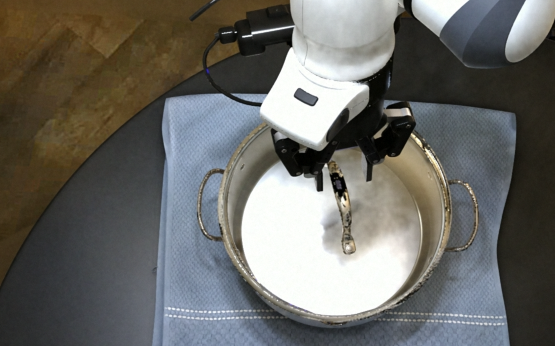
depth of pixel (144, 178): 4 ft
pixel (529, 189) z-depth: 4 ft
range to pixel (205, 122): 4 ft
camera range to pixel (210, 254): 4 ft
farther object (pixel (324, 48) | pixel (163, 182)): pixel (163, 182)
